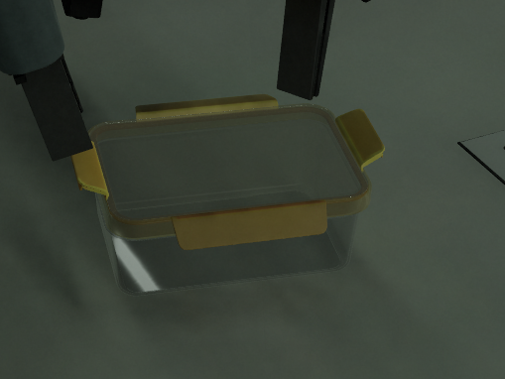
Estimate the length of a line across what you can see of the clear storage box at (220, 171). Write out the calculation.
Real size ≈ 22.5 cm
Edges: (78, 185), (382, 157)
Size in pixels = √((382 − 78)² + (185 − 157)²) = 305 px
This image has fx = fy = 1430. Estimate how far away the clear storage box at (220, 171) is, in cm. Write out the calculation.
Depth = focal length × real size / size in pixels = 1430 × 22.5 / 305 = 105.5 cm
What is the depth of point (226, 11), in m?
1.422
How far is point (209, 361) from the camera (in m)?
1.001
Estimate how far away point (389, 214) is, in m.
1.157
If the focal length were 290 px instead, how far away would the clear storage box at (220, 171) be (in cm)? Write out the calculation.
Depth = focal length × real size / size in pixels = 290 × 22.5 / 305 = 21.4 cm
